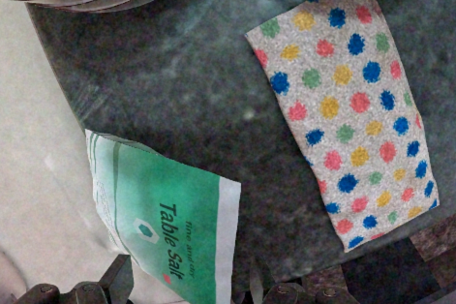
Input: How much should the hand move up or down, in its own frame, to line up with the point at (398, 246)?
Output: 10.6 centimetres down
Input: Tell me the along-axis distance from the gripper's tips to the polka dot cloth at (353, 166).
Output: About 3.9 centimetres
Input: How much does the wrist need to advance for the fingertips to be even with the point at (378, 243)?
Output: About 6.1 centimetres
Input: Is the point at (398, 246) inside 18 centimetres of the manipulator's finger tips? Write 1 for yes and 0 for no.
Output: 0
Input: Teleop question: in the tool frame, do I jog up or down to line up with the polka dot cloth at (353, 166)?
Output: Up
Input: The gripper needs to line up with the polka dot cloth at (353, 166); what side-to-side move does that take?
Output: 11.7 centimetres to the right
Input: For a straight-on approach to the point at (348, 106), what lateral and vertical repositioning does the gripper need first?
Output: 10.7 centimetres to the right, 9.6 centimetres up
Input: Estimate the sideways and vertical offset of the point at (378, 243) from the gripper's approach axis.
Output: 16.5 centimetres to the right, 2.2 centimetres down
